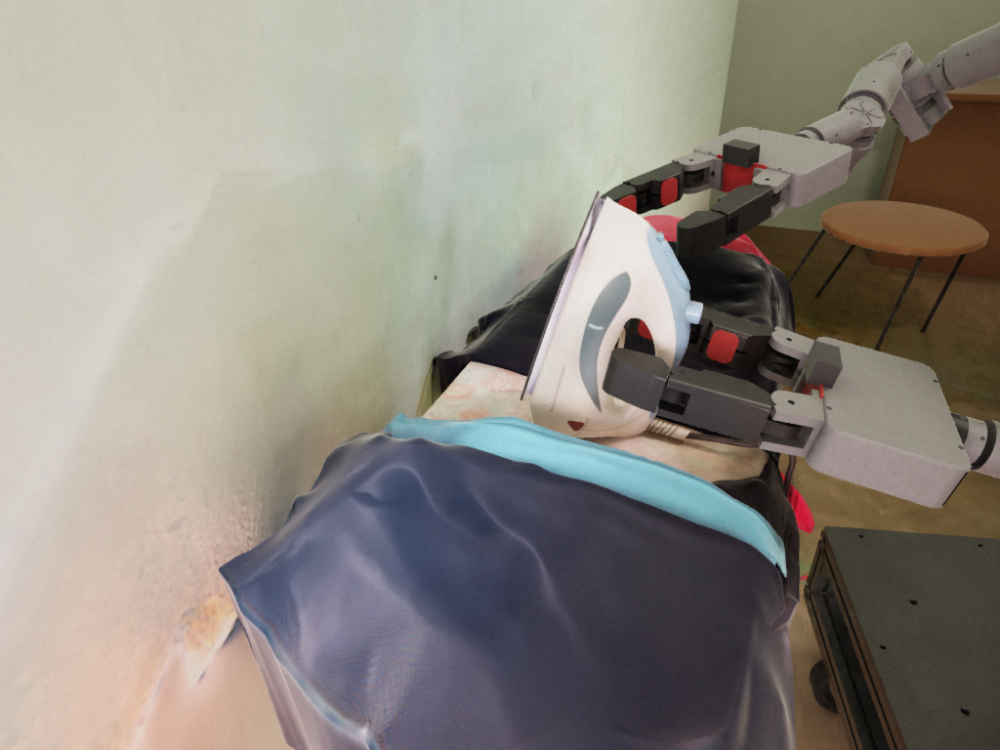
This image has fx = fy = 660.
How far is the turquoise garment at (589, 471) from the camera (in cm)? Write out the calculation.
True size ≈ 32.1 cm
Edge pixels: (443, 419), (783, 541)
Size in the image = √((783 − 443)² + (541 − 419)²) = 361 px
Depth = focal length × true size / size in the image = 660 × 32.1 / 361 = 58.7 cm
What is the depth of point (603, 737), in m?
0.43
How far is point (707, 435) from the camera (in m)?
0.68
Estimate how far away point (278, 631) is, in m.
0.49
